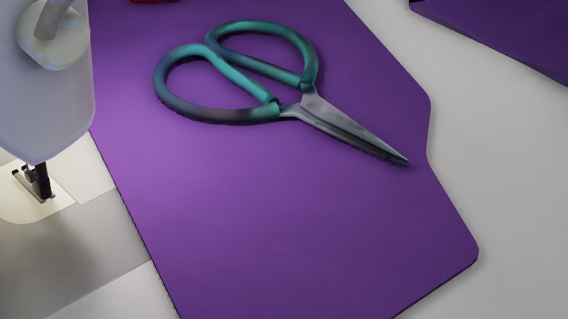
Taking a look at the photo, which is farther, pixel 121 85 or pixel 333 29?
pixel 333 29

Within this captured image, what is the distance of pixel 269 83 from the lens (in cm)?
74.8

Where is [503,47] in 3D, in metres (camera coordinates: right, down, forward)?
(0.151, -0.077, 0.787)

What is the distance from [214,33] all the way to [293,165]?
136 millimetres

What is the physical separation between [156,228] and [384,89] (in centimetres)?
19.2

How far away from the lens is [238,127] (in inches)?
28.10

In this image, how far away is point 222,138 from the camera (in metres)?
0.707

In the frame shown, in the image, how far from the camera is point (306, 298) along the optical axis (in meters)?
0.607

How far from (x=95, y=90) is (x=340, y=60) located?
165mm

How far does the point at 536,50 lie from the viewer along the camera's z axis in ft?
2.556

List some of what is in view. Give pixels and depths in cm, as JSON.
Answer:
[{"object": "lamp", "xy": [54, 26], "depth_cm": 51.3}, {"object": "green handled scissors", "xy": [327, 116], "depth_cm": 71.3}]

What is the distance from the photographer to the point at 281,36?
78.5 cm

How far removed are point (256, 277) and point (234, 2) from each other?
0.271m

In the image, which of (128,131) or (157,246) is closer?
(157,246)

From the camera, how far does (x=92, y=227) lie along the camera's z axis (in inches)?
25.68

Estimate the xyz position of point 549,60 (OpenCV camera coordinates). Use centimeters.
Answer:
(17.9, -6.7, 76.7)

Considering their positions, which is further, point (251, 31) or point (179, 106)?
point (251, 31)

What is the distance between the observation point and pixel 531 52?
30.69 inches
